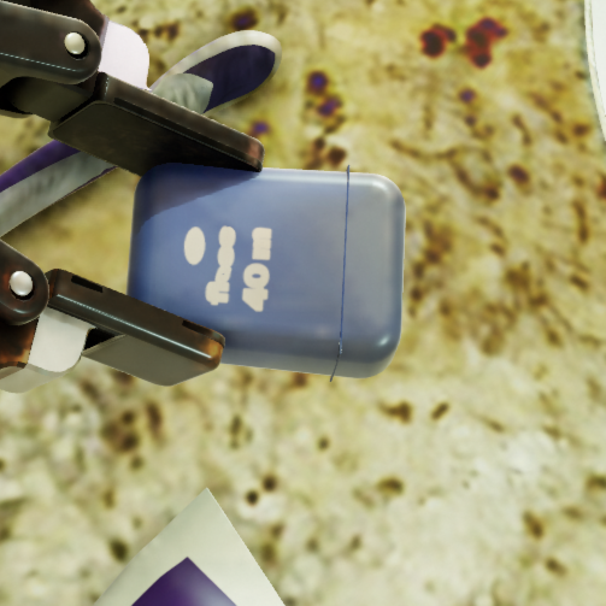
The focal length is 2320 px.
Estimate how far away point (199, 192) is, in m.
0.441
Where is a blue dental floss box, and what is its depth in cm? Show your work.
Location: (237, 253)
Edge pixels: (127, 265), (403, 275)
Apparent span = √((403 - 127)² + (275 - 265)²) = 276 px
Real span ≈ 5.2 cm
Distance from the camera = focal length × real span / apparent span = 2320 × 5.2 / 276 = 43.7 cm
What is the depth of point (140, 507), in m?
0.525
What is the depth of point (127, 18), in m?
0.575
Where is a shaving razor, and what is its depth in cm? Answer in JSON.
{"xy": [245, 52], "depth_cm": 55.3}
